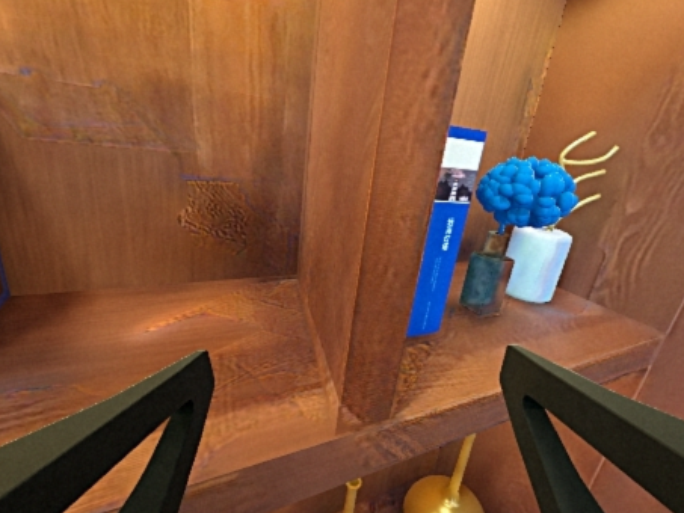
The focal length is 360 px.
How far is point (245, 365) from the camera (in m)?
0.307
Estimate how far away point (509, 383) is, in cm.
10.4
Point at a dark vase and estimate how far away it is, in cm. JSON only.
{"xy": [480, 272], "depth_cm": 44.3}
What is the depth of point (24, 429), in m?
0.222
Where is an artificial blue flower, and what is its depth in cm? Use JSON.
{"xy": [536, 202], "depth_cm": 36.5}
